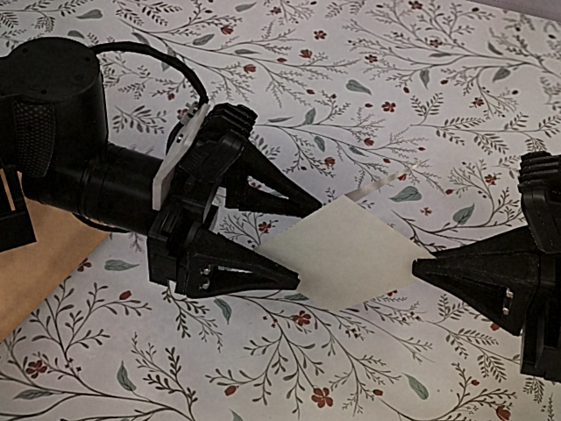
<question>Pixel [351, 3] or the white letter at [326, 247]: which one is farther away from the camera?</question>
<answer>pixel [351, 3]</answer>
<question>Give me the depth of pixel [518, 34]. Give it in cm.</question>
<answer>80.5cm</answer>
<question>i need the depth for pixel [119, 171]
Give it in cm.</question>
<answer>42.4cm</answer>
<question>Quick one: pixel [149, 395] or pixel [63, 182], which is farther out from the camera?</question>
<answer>pixel [149, 395]</answer>
